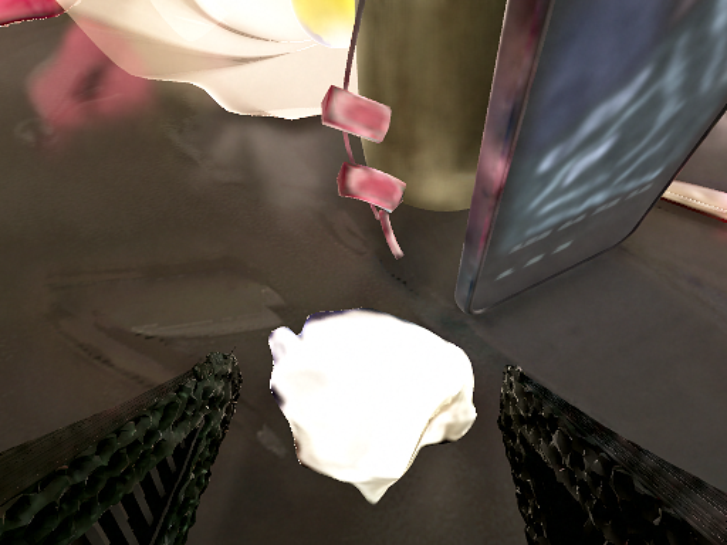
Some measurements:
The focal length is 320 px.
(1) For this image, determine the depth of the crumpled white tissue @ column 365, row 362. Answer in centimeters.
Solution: The camera is 9.2 cm from the crumpled white tissue @ column 365, row 362.
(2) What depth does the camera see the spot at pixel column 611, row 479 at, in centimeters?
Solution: That's 5.4 cm.
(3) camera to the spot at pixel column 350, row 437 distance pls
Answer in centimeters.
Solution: Its depth is about 8.4 cm.
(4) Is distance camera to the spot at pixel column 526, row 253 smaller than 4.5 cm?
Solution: No.
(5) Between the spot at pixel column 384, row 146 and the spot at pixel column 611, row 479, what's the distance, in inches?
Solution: Just about 4.5 in.
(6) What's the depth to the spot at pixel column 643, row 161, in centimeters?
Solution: The camera is 9.4 cm from the spot at pixel column 643, row 161.
